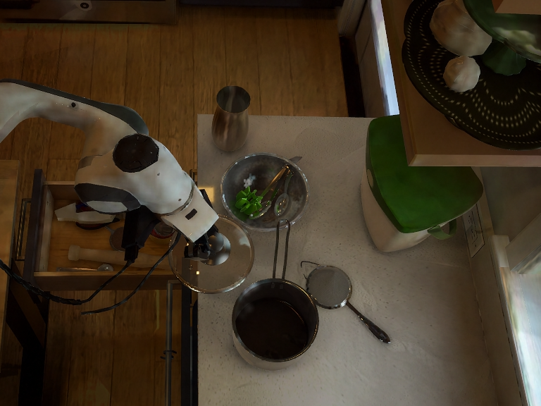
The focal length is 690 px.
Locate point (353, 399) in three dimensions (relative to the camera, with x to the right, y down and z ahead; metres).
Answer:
(0.170, 0.402, 1.423)

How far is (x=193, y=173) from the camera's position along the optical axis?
1.702 meters

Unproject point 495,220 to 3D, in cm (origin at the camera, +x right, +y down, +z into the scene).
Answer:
(49.0, 3.9, 151.1)

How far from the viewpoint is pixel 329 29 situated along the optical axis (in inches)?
121.03

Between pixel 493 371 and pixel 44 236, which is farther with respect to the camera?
pixel 44 236

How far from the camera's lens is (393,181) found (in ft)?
4.640

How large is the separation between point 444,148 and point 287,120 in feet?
2.238

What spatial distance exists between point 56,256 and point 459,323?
1025 mm

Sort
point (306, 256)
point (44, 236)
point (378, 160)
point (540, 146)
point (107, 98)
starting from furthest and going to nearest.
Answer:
point (107, 98), point (44, 236), point (306, 256), point (378, 160), point (540, 146)

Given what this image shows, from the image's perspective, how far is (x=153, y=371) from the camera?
230.6 centimetres

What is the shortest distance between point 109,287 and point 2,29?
1594mm

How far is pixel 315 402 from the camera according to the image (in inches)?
55.57

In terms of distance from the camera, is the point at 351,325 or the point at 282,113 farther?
the point at 282,113

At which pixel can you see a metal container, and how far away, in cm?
(228, 125), 156.4 cm

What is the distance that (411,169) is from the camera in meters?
1.428

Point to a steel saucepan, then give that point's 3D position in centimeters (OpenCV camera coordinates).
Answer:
(269, 332), at (-0.2, 27.2, 146.0)

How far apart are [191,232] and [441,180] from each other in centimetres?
55.9

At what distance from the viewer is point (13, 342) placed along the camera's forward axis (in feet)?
7.542

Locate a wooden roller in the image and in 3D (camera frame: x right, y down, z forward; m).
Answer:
(73,251), at (-0.506, 0.124, 1.787)

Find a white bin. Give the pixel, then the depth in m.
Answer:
(440,199), 1.401 m

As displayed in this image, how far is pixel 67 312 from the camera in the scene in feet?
7.758
